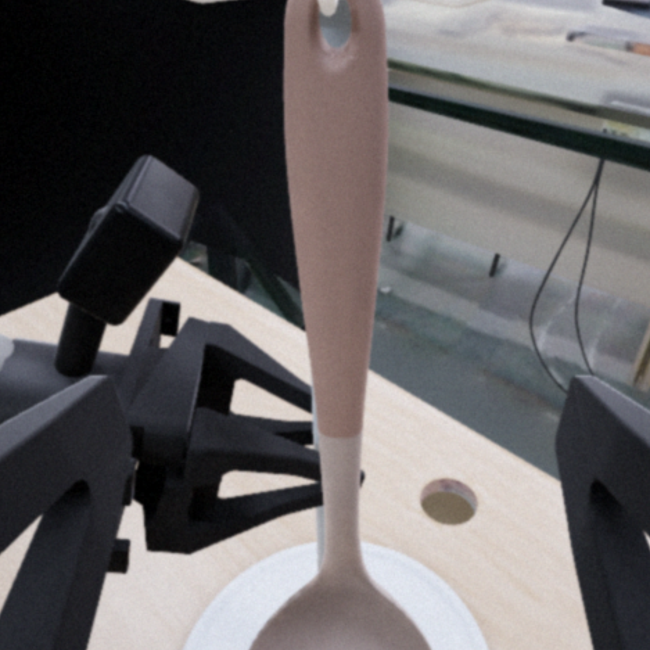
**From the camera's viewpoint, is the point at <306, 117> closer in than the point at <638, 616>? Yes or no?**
no

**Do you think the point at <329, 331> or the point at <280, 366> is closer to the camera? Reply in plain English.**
The point at <329, 331> is nearer.

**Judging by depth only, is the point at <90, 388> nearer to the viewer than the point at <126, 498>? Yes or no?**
yes

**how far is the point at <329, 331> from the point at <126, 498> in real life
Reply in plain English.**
The distance is about 9.7 cm.

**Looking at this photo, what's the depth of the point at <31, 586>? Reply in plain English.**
About 7.7 cm from the camera.

